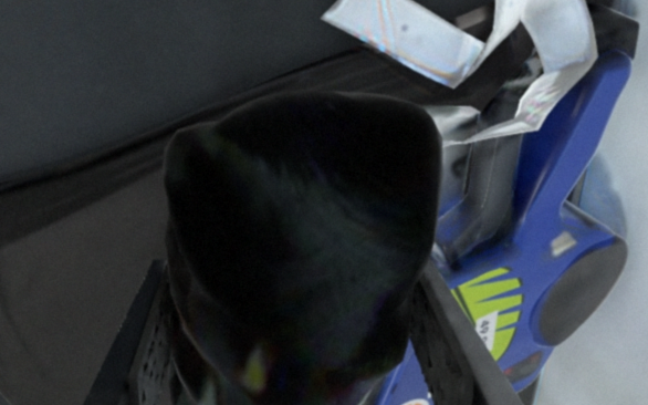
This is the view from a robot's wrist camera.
Operator: Does the spot at <195, 278> appear closer to the camera than the spot at <573, 268> in this picture?
Robot: yes
Operator: In this picture, how far from the camera is the spot at <553, 145>?
Robot: 270mm
Operator: Tell me the distance from the viewpoint to the spot at <291, 210>.
Robot: 130mm
Operator: depth from camera for the spot at <340, 110>
Robot: 146mm
Operator: Checking: how far is the spot at <226, 354> from my camera right now?
Robot: 145mm
